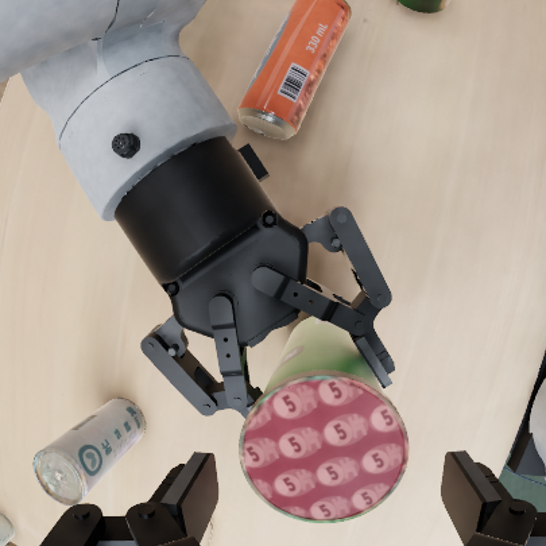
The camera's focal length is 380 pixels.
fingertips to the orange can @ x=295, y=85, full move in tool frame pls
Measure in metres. Go 0.025 metres left, 0.227 metres up and 0.167 metres forward.
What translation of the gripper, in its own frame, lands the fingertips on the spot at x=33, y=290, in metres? Measured from the fingertips in the gripper's frame, the spot at x=33, y=290 lies 0.329 metres left, 0.059 metres up and 0.216 metres forward.
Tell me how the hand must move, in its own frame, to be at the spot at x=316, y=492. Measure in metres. 0.006 metres left, 0.019 metres down and 0.012 metres forward in the hand's frame.
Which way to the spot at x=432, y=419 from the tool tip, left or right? Hmm, right.
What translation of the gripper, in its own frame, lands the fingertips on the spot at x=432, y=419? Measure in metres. In the end effector's own frame, reaching the spot at x=432, y=419 takes a move of 0.107 metres right, 0.076 metres down and 0.222 metres forward.
